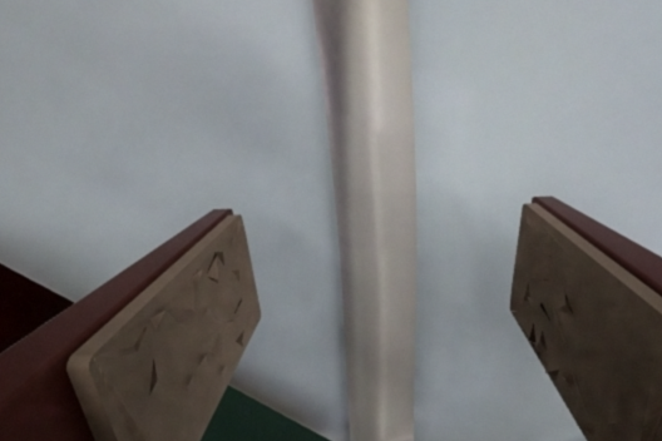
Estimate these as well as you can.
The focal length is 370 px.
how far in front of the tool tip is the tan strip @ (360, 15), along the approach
3 cm
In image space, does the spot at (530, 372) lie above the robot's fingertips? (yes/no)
no
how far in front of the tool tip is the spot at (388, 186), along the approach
3 cm
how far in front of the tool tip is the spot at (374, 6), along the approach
3 cm
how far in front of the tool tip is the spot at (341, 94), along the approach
3 cm
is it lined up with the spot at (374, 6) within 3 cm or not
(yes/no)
no
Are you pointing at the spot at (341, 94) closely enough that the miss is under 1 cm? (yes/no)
no
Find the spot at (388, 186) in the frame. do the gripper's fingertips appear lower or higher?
lower
